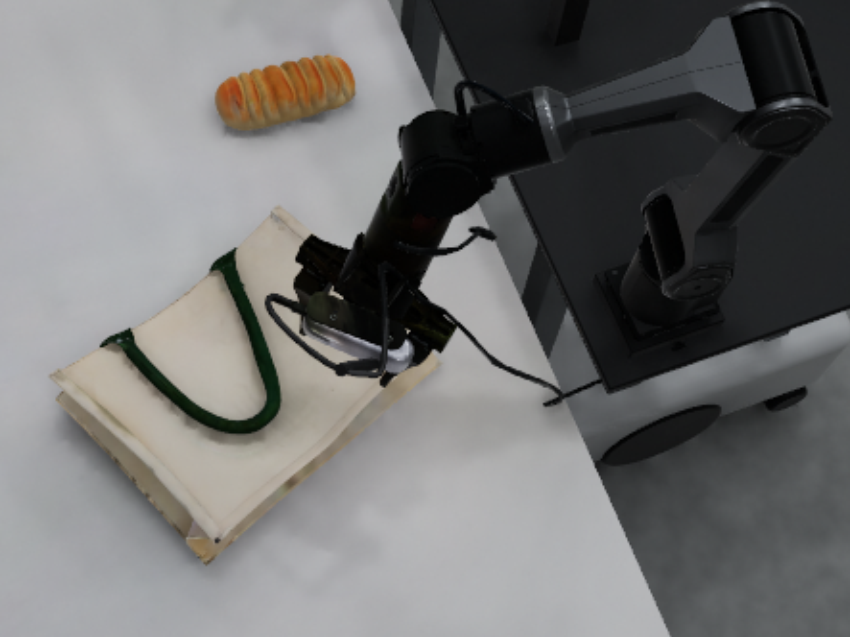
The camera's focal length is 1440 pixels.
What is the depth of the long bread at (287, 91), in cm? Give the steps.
Real size ≈ 15.3 cm
Edges: (217, 108), (352, 76)
Apparent size = sqrt((352 - 217)^2 + (108 - 76)^2) = 139 px
Depth = focal length * real size / apparent size = 1440 * 15.3 / 139 = 158.5 cm
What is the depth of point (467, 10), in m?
1.593
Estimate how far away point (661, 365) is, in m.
1.441
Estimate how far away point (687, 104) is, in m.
1.033
